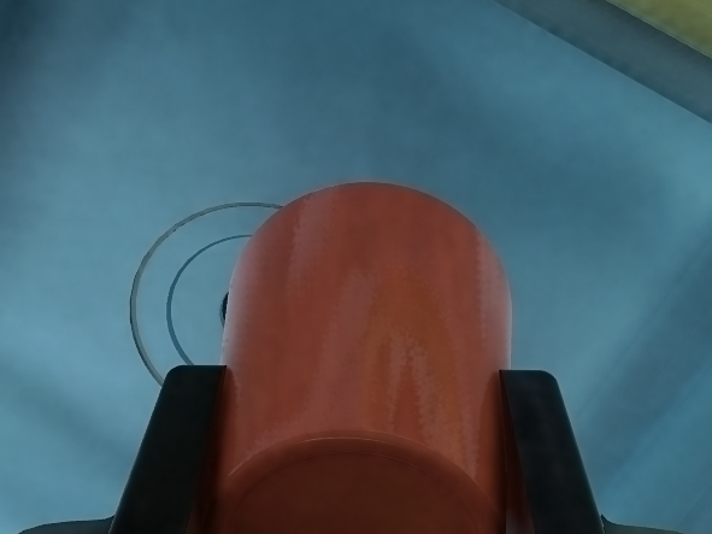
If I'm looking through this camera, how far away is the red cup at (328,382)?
The depth is 4.3 inches.
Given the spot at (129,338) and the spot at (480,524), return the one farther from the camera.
I think the spot at (129,338).
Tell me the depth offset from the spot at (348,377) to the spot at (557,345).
About 5.5 inches further away.
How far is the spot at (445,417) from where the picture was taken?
That's 4.3 inches.
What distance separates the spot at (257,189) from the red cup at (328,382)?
5.2 inches
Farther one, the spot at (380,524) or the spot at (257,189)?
The spot at (257,189) is the more distant one.
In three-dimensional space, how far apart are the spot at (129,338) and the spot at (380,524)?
I'd say 6.2 inches.
